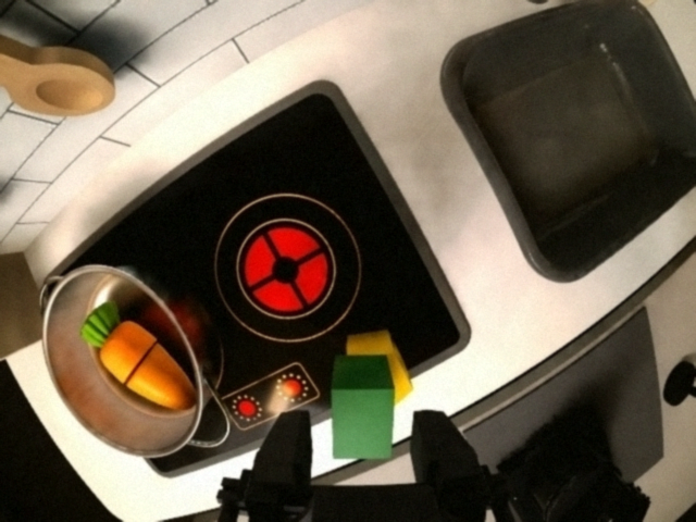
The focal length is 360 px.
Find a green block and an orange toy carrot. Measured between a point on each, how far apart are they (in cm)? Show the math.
Green block: pixel (364, 385), depth ≈ 14.4 cm
Orange toy carrot: pixel (175, 386), depth ≈ 19.8 cm
Offset in the image plane ≈ 11.7 cm
Depth offset = 19.8 - 14.4 = 5.4 cm
Straight-line distance = √(offset in the image plane² + depth offset²) = √(11.7² + 5.4²) = 12.9 cm
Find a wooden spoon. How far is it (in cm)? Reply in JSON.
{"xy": [48, 73], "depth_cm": 8.0}
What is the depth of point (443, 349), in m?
0.220
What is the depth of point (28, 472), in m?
0.897
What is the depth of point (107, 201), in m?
0.214
